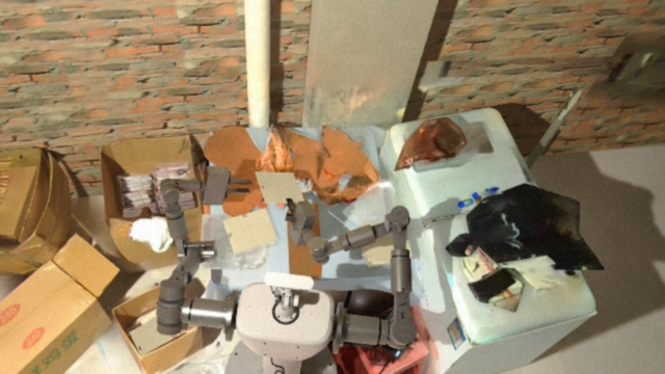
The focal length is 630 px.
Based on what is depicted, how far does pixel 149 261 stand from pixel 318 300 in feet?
4.660

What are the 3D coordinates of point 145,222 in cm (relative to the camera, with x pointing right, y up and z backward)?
(-84.1, -16.2, -283.2)

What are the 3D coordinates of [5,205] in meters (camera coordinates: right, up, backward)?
(-1.549, -0.086, -2.976)

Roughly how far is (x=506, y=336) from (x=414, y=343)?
469 millimetres

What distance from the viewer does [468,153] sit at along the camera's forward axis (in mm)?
2781

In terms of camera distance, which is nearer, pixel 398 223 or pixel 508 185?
pixel 398 223

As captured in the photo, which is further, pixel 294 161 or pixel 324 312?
pixel 294 161

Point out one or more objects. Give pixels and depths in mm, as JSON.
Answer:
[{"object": "black case", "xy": [486, 289], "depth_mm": 2483}, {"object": "card", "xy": [280, 183], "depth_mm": 2602}, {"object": "black bag", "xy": [516, 211], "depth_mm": 2654}]

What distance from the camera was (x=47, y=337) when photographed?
2767 mm

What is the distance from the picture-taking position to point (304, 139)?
296.7 centimetres

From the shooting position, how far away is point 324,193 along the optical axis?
2833mm

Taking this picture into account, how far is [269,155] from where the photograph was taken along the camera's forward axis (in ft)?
9.457

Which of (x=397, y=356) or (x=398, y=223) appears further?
(x=397, y=356)

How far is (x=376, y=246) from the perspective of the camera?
2696mm

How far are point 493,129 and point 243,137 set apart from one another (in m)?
1.166

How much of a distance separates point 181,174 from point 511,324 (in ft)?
5.966

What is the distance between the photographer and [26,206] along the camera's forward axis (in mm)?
3024

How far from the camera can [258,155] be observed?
114.56 inches
